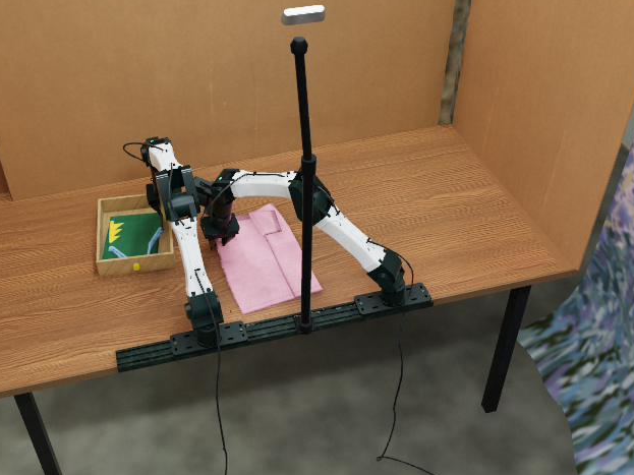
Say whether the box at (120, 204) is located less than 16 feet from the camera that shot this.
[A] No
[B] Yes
B
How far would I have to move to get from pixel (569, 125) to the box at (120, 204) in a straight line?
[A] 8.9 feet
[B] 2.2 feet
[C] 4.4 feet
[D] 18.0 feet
C
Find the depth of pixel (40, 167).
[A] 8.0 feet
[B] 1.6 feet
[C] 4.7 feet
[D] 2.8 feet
A
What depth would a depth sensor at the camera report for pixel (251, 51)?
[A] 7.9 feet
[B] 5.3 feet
A
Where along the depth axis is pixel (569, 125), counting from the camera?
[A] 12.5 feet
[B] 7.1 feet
B
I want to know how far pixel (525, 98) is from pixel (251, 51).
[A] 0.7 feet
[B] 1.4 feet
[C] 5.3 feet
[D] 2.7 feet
D
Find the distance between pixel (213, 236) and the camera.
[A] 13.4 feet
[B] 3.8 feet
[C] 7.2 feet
C
